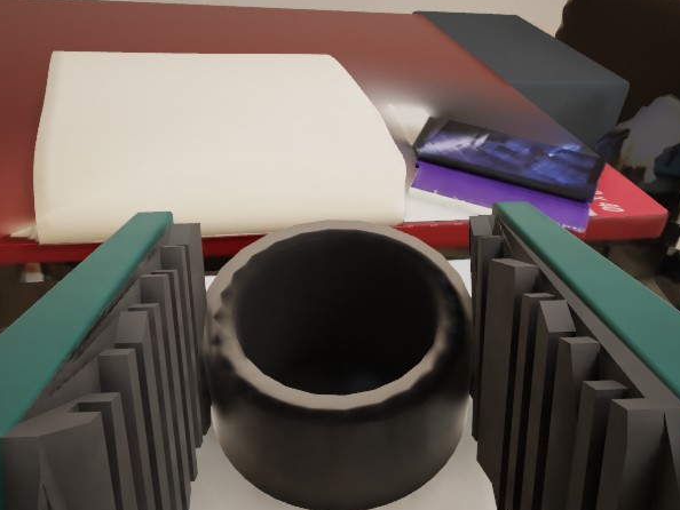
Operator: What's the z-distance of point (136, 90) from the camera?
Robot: Around 80.9 centimeters
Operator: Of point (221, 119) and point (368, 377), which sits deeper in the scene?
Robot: Point (221, 119)
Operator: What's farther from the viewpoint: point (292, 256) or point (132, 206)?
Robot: Point (132, 206)
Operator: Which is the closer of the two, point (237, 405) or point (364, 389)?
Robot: Point (237, 405)
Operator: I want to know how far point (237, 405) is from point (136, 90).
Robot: Around 80.4 centimeters
